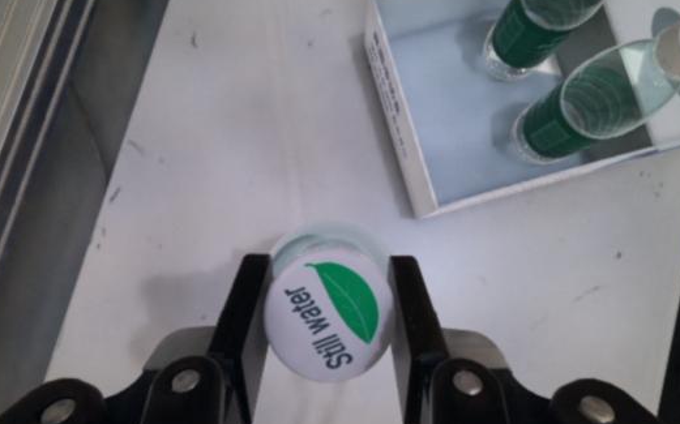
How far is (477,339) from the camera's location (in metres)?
0.080

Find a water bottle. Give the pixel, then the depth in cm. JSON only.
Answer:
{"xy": [554, 5], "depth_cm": 29.3}

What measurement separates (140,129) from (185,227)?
11.6 centimetres

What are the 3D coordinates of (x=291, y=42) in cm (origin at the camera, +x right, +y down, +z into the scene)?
(-5.2, -18.2, 42.1)

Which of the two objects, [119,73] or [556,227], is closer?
[556,227]

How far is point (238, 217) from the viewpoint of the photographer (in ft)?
1.311

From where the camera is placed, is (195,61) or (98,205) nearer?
(195,61)

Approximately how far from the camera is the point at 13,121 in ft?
1.405

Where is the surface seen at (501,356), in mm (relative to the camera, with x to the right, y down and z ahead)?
(32, 29, 76)

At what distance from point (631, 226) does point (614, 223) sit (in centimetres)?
1.8

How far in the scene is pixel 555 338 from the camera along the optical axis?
386 mm

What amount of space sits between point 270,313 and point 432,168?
13.32 inches

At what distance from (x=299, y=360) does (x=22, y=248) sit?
679mm

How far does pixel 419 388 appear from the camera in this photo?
2.96 inches

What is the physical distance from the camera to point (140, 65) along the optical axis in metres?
0.740

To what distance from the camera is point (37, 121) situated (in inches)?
18.06

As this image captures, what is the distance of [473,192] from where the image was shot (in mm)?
399
